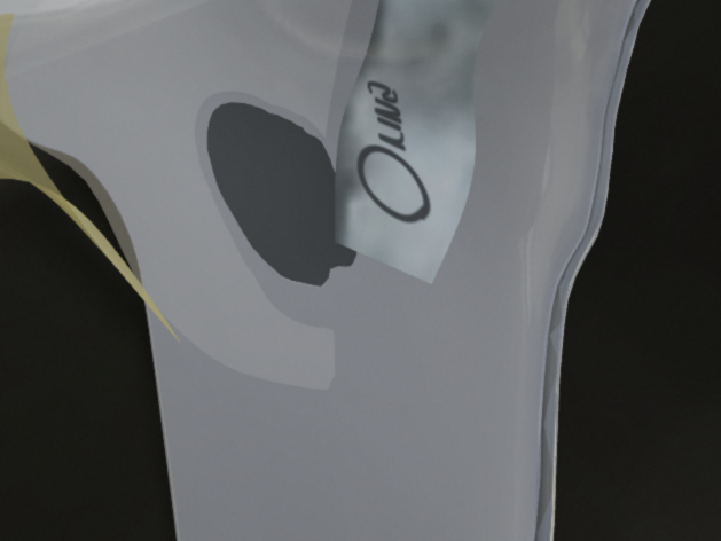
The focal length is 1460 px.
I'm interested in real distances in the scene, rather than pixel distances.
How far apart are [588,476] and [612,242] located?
63mm

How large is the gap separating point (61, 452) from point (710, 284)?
169 millimetres

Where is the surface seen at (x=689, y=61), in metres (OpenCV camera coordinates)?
(0.092, -0.058, 0.405)

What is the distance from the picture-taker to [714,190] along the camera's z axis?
39.0 centimetres

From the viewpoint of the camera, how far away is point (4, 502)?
0.343 metres

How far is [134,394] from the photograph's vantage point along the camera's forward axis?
35.5 centimetres

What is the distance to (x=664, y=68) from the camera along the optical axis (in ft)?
1.325

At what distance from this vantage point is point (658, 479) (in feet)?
1.171

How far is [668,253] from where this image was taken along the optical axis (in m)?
0.381

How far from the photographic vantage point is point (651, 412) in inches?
14.32

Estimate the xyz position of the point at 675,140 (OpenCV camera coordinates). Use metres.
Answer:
(0.085, -0.035, 0.395)

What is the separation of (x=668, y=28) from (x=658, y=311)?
0.284ft

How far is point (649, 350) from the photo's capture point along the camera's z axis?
370mm
